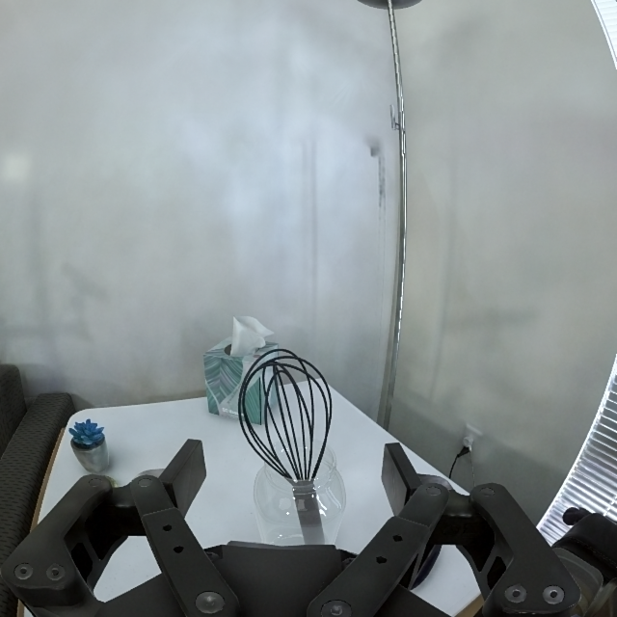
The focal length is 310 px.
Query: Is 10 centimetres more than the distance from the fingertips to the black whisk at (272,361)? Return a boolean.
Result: true
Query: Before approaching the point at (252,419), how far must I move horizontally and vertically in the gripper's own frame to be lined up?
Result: 10.0 centimetres left; 16.4 centimetres down
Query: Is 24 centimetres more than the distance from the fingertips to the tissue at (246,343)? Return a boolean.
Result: false
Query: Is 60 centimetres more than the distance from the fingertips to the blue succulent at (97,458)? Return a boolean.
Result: true
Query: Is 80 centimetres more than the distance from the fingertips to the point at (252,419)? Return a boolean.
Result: true
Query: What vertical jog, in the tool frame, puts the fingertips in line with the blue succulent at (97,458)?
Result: 16.7 centimetres down
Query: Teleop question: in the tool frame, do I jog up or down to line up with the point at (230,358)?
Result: down
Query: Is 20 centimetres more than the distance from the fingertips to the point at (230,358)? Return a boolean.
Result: false
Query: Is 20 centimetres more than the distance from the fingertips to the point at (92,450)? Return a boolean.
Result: false
